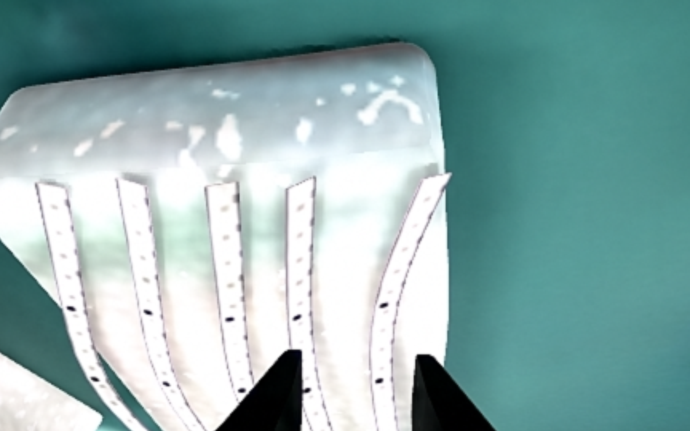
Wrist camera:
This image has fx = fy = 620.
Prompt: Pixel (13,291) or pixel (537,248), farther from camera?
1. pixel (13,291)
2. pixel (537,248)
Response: 1. pixel (13,291)

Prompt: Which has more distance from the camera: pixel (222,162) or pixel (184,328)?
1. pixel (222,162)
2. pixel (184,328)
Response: 2. pixel (184,328)

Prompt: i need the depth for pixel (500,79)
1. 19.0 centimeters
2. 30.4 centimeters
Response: 1. 19.0 centimeters

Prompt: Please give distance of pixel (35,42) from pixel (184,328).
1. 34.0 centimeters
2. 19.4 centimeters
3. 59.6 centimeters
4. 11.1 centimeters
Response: 4. 11.1 centimeters

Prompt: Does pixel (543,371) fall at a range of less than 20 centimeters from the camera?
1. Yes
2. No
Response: 2. No

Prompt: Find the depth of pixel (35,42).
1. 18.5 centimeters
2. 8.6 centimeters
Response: 1. 18.5 centimeters

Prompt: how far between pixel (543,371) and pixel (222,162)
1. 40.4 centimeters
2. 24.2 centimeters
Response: 2. 24.2 centimeters

